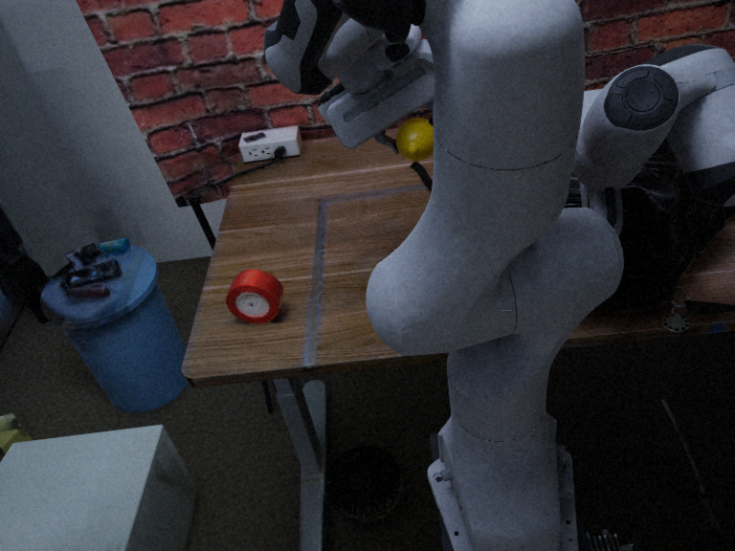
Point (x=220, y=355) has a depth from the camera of 111.7 cm.
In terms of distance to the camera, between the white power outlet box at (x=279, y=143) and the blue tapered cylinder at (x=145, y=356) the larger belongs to the blue tapered cylinder.
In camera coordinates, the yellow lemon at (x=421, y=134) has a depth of 96.8 cm.
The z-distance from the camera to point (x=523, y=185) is 48.8 cm.
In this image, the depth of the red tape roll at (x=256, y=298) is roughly 112.2 cm.
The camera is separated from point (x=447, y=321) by 60.0 cm.
